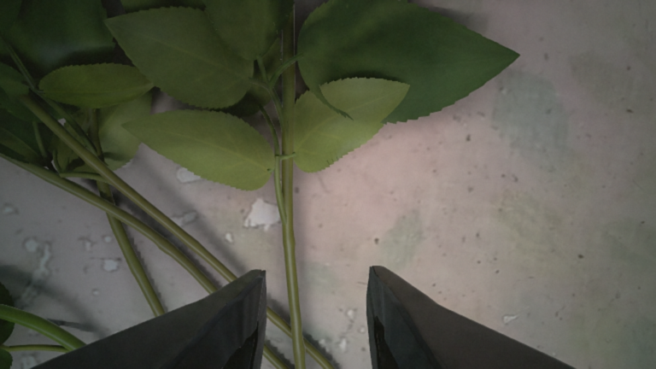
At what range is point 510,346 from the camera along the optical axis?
5.4 cm

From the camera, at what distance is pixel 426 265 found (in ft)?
0.647

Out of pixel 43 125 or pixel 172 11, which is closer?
pixel 172 11

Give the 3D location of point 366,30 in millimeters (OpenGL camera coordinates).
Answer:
(15, 62, -168)

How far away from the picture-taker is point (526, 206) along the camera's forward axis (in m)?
0.194

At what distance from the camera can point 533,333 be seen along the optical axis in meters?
0.207

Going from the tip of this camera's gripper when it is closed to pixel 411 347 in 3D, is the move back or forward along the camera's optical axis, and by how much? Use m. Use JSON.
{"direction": "back", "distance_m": 0.052}

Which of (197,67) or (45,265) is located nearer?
(197,67)

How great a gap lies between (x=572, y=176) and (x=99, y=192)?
210 millimetres

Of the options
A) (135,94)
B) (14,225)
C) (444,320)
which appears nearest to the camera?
(444,320)

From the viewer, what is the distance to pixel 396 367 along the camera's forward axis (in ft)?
0.303

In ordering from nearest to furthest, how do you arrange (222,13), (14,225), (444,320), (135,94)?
1. (444,320)
2. (222,13)
3. (135,94)
4. (14,225)

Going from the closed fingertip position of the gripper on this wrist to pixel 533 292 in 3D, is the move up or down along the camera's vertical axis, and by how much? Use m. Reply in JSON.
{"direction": "down", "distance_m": 0.024}

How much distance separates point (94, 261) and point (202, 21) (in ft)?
0.396

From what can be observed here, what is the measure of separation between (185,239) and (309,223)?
0.176 feet

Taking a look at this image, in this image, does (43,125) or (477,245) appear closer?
(43,125)

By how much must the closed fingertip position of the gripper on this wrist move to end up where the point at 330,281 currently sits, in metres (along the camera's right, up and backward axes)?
(0.004, -0.017, -0.086)

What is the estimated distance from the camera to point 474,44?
16.3cm

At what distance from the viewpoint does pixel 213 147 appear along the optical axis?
162mm

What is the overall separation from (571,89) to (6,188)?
250 millimetres

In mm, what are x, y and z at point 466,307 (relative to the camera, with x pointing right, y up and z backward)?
(67, -59, -202)

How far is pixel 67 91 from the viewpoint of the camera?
0.491 ft

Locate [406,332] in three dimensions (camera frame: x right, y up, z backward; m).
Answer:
(0.012, -0.022, -0.062)

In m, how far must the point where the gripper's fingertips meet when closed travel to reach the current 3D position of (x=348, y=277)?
0.088

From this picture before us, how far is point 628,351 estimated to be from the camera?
0.694 feet
